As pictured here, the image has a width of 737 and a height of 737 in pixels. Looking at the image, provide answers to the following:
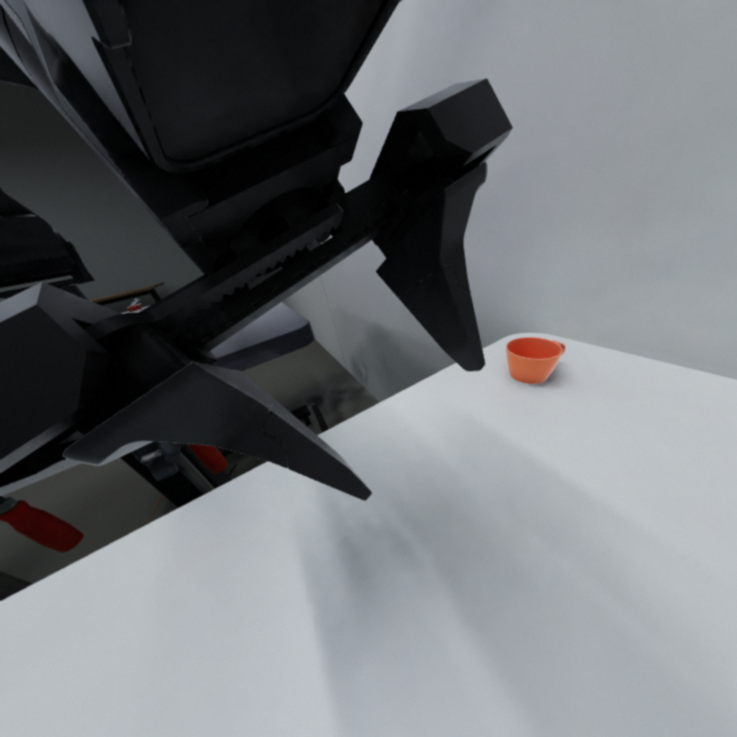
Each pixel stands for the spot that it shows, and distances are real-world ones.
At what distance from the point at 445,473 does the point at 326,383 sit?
1.433 meters

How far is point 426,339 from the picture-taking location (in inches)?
27.12

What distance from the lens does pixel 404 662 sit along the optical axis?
0.415ft

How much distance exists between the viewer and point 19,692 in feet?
0.473

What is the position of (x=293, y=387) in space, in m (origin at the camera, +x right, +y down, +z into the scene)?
(-0.539, 0.134, 1.638)

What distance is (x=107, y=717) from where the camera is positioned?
130 mm

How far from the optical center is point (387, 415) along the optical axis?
292 mm

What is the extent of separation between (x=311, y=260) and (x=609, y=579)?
0.794 ft

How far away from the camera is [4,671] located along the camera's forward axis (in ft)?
0.505

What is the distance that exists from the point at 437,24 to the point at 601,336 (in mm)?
527

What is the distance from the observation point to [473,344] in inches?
4.07

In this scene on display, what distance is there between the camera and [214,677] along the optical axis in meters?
0.134

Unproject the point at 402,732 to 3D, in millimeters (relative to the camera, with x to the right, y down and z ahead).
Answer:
(16, 174, 109)

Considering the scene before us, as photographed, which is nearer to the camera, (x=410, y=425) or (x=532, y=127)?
(x=410, y=425)

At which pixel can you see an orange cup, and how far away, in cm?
(533, 366), 27.0 cm

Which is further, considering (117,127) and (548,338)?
(548,338)

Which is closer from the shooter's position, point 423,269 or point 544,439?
point 423,269

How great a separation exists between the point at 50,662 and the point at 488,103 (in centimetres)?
39.4
